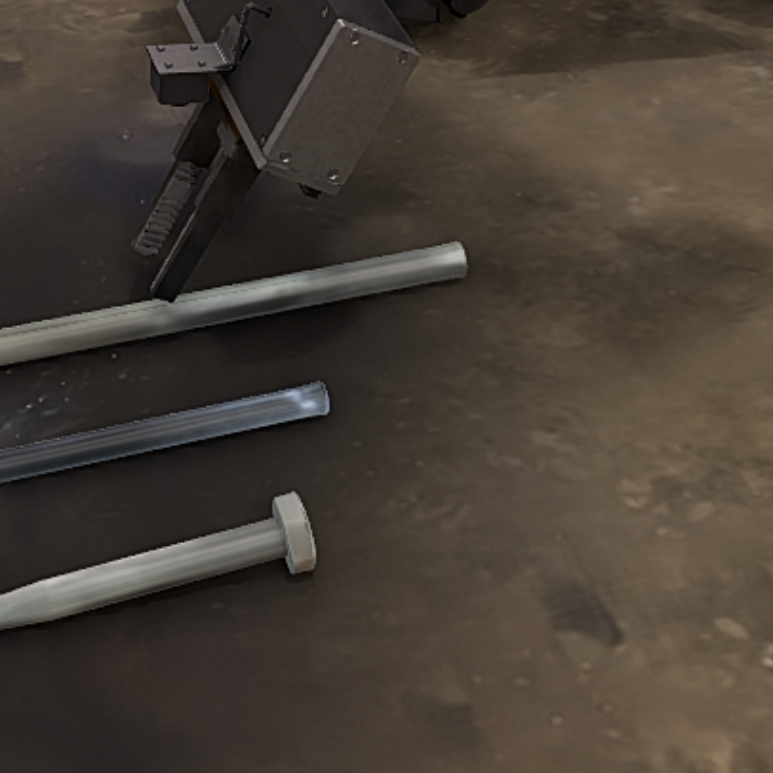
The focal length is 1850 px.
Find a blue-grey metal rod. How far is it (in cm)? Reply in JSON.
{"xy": [61, 455], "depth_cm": 86.9}
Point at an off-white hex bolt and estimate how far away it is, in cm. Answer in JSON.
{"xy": [109, 587], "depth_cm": 79.6}
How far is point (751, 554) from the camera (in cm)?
82.0
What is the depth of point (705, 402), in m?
0.901
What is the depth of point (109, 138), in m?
1.108
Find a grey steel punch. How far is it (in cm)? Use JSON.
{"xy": [404, 269], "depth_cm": 96.8}
